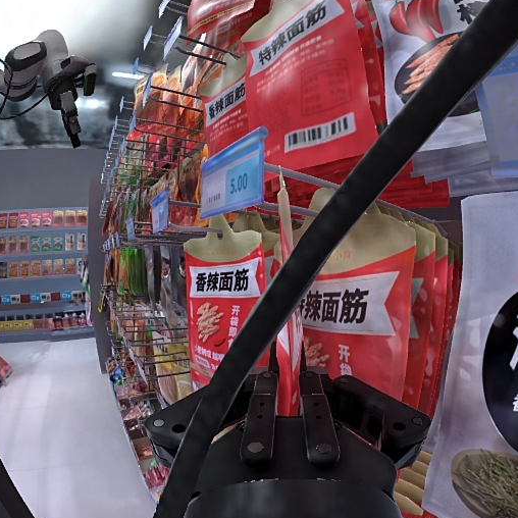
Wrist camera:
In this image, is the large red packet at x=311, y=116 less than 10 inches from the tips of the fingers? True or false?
true

